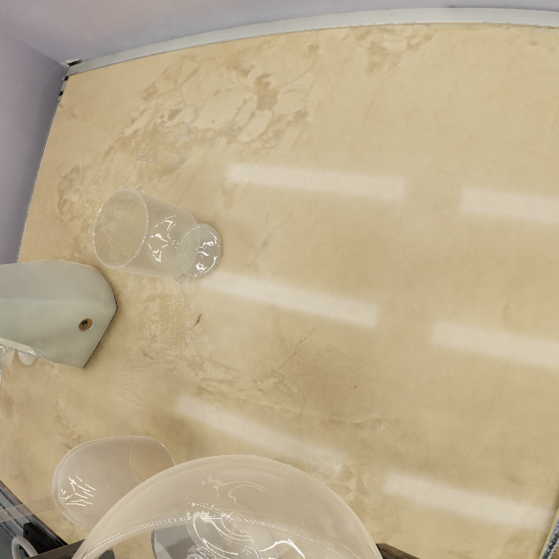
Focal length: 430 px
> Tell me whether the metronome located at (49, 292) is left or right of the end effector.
left
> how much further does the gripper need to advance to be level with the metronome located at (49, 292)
320 millimetres
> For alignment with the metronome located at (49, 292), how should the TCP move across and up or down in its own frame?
209 millimetres left; 60 millimetres down
